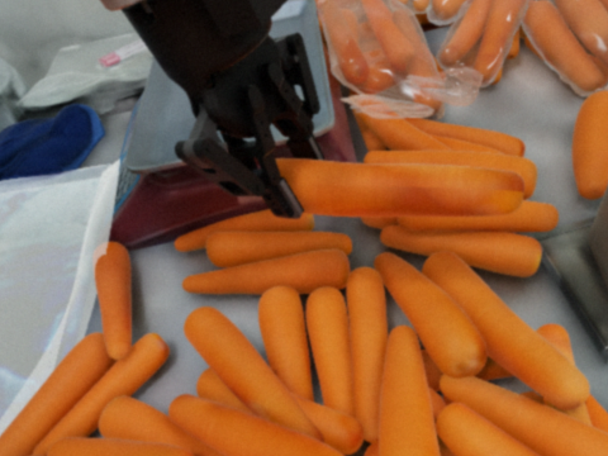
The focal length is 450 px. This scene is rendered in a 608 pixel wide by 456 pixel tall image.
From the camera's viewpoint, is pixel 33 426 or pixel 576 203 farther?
pixel 576 203

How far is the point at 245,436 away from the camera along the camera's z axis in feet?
1.09

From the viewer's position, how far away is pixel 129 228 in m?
0.57

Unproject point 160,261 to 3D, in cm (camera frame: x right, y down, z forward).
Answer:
(-17.8, 4.2, 57.3)

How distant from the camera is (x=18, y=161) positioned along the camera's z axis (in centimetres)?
73.8

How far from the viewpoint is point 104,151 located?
761mm

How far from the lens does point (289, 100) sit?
32.3 centimetres

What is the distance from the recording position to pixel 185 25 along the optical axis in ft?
0.82

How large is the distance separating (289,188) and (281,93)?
6.7 cm

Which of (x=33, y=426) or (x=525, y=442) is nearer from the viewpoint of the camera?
(x=525, y=442)

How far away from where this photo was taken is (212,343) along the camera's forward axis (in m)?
0.41

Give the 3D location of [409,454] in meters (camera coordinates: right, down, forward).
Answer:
(0.067, 0.143, 0.274)

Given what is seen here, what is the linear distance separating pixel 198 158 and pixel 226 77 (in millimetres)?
53

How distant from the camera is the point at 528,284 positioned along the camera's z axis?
0.44m

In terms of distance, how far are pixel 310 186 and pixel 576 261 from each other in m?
0.29

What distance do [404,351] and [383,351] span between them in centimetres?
2.9

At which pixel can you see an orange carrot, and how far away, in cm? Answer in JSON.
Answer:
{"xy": [413, 199], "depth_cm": 31.0}
